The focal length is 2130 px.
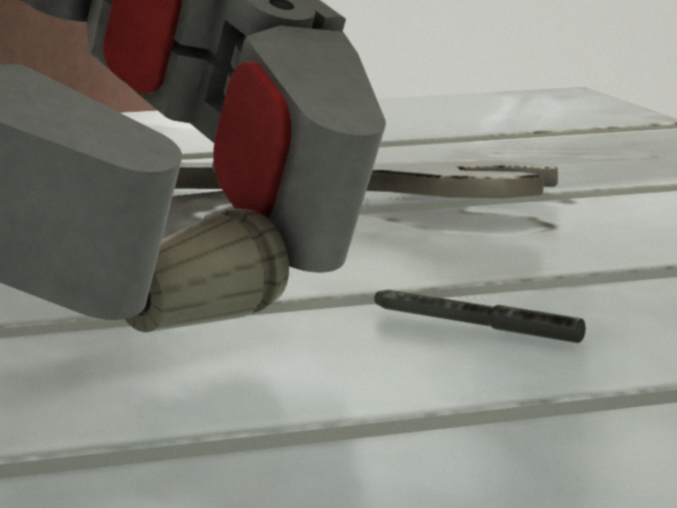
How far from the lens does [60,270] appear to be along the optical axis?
1.369ft

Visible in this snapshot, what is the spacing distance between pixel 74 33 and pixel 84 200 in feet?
2.473

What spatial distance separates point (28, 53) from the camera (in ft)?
3.764

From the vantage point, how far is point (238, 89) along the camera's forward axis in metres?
0.467

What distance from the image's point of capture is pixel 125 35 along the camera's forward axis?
0.506 metres

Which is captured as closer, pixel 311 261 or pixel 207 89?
pixel 311 261

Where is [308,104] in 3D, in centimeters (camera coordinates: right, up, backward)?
(-0.6, 3.2, -44.9)

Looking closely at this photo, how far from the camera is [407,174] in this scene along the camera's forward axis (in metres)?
0.580

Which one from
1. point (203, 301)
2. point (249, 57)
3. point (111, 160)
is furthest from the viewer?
point (249, 57)

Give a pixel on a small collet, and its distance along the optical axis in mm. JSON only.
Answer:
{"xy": [242, 279], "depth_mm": 444}

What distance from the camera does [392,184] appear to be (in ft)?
1.917

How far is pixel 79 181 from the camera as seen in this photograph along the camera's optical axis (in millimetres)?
408

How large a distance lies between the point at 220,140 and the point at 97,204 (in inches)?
2.83

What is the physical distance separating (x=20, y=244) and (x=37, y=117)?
0.025 metres

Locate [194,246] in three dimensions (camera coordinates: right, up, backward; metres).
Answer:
(-0.030, 0.002, -0.441)

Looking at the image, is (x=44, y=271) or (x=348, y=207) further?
(x=348, y=207)

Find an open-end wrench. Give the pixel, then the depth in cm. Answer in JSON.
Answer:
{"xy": [393, 178], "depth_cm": 58.4}

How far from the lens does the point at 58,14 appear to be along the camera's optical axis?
1.769ft
